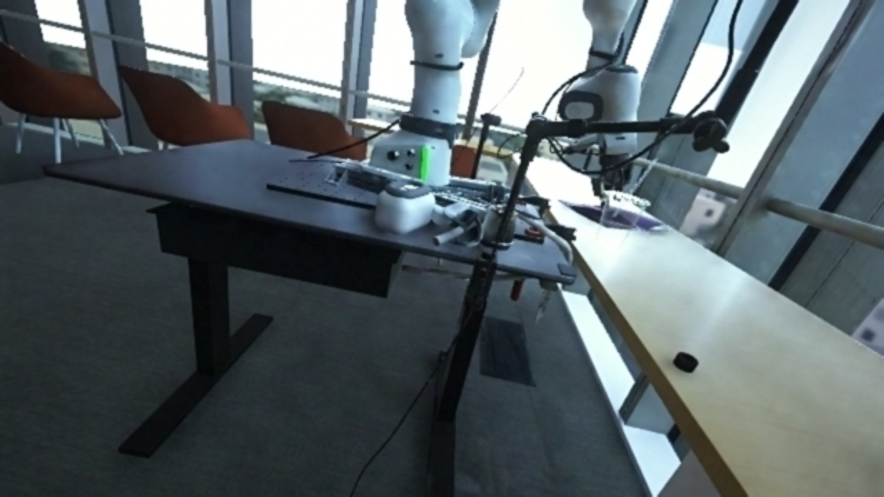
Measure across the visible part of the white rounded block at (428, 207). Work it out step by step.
Actual span ≈ 18.7 cm
Endpoints: (375, 207), (469, 207)
Span in the image = 469 - 375 = 94 px
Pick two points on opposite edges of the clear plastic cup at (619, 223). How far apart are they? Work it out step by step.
Actual span ≈ 11.7 cm
Endpoints: (612, 249), (626, 201)
Span in the image = √((626 - 612)² + (249 - 201)²) = 50 px
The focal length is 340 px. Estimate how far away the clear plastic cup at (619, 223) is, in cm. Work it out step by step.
Distance = focal length × actual span / span in the image = 340 × 11.7 / 50 = 79.6 cm
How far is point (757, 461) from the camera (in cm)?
30.0
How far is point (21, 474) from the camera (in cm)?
77.9
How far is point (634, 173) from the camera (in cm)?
186.9
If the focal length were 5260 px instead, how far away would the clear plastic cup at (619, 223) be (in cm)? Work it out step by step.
Distance = focal length × actual span / span in the image = 5260 × 11.7 / 50 = 1230.8 cm
